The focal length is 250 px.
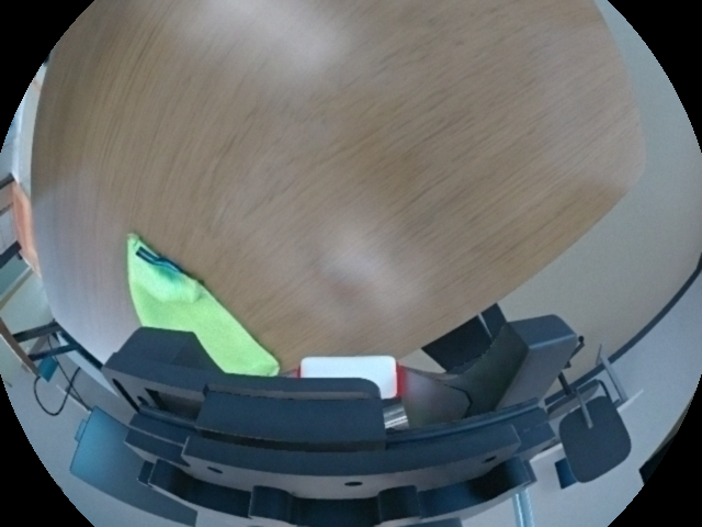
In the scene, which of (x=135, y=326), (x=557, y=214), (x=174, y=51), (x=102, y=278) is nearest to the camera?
(x=174, y=51)

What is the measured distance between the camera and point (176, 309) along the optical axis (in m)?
0.188

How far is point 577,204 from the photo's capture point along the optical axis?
0.127m

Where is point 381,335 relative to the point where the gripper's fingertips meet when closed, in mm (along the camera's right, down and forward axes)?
(27, -11, 50)

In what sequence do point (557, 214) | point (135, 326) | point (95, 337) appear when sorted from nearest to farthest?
1. point (557, 214)
2. point (135, 326)
3. point (95, 337)

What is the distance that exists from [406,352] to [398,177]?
156mm

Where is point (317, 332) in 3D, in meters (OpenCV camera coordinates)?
(-0.027, 0.055, 0.198)

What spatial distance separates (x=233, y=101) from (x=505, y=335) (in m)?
0.147

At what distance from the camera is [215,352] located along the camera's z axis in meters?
0.223

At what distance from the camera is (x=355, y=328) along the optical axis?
19.5cm

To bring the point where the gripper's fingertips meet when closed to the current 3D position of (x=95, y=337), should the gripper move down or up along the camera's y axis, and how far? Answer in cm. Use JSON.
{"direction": "down", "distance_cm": 5.0}

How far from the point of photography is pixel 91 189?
120 millimetres

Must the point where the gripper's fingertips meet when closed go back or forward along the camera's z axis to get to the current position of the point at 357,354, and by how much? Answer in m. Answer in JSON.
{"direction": "forward", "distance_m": 0.065}

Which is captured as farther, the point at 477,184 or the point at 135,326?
the point at 135,326

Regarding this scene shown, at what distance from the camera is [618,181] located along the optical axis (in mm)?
111

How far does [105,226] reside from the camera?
0.140 meters

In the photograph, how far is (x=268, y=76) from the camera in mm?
95

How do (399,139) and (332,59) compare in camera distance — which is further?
(399,139)

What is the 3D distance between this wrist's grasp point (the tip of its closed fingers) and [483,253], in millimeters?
119

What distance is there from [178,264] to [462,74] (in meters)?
0.219

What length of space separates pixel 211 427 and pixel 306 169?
121 mm

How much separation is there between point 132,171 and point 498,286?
275 mm

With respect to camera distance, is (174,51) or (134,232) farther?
(134,232)

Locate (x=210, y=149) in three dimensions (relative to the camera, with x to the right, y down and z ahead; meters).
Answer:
(-0.078, -0.063, 0.115)

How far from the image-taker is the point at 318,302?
179 mm

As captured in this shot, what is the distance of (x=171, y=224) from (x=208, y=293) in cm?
6.0

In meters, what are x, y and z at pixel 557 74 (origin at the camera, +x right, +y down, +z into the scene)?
(0.118, -0.108, 0.081)
